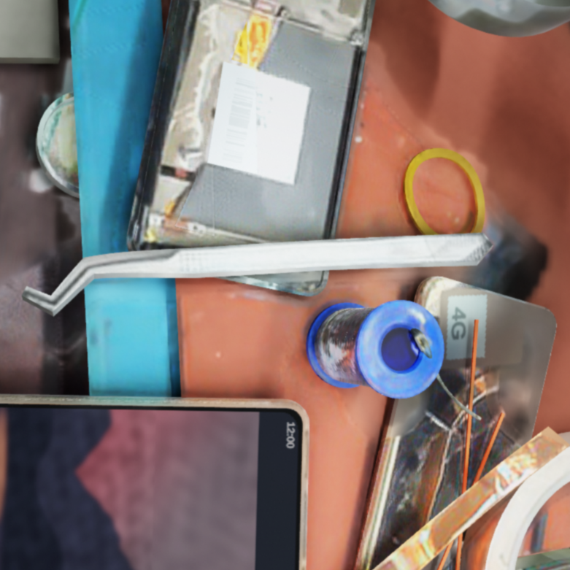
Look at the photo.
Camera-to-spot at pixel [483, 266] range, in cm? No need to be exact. 31
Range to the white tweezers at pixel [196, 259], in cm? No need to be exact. 26
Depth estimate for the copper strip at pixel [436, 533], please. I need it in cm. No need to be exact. 27
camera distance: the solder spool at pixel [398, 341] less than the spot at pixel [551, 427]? Yes
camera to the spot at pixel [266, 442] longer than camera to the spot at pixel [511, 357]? No
